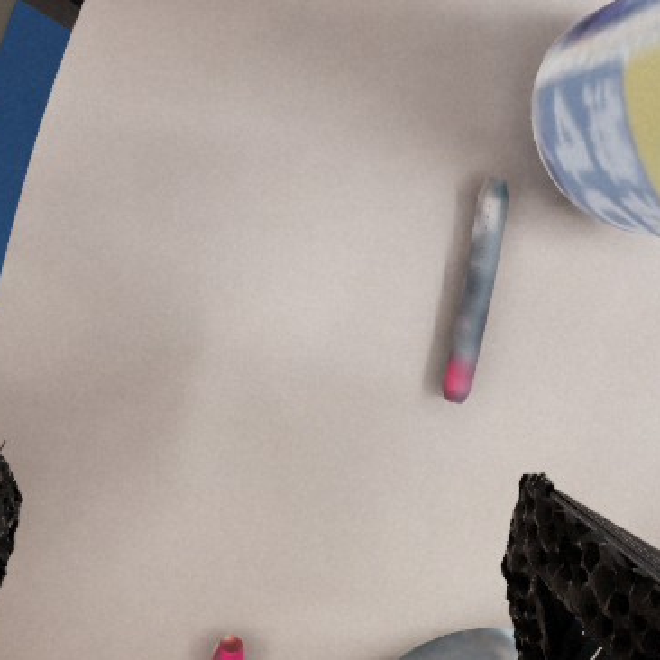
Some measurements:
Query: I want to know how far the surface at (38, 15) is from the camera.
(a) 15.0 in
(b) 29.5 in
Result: (b)
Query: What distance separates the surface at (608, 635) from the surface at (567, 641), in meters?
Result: 0.019 m.
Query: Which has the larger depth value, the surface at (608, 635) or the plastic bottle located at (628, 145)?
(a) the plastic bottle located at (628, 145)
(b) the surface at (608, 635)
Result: (a)
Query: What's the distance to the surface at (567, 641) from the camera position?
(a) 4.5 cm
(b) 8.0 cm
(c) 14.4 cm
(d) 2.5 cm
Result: (b)
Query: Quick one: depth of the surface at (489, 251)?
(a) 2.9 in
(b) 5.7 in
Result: (b)
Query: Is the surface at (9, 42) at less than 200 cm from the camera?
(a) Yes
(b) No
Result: (a)
